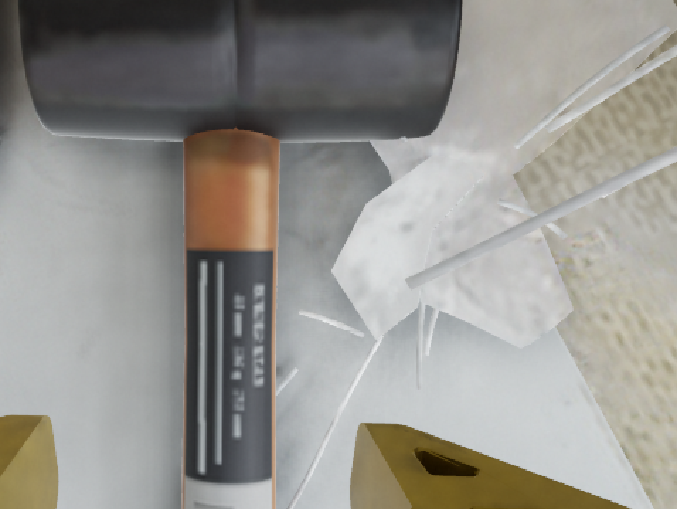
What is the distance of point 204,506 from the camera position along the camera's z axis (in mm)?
136

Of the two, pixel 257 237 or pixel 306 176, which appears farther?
pixel 306 176

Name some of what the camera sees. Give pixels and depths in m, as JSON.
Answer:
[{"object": "black rubber mallet", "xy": [201, 4], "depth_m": 0.117}]

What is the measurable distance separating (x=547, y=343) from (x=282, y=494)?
0.210 feet

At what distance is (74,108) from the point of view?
4.89 inches

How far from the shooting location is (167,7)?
116 mm

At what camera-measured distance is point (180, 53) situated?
0.119 m

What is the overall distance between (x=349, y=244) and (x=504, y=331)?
0.032 m

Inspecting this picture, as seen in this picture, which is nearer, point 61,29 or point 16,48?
point 61,29

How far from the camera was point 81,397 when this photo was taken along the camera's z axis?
0.155 metres

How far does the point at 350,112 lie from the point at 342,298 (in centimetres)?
4.7

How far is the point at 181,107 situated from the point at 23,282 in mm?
59

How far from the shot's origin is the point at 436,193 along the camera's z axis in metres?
0.143

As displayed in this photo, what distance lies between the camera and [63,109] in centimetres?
12.5

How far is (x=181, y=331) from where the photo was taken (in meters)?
0.158

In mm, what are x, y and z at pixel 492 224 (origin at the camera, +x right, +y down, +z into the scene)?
(27, -6, 144)

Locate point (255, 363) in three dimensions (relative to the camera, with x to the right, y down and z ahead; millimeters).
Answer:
(-15, 20, 136)
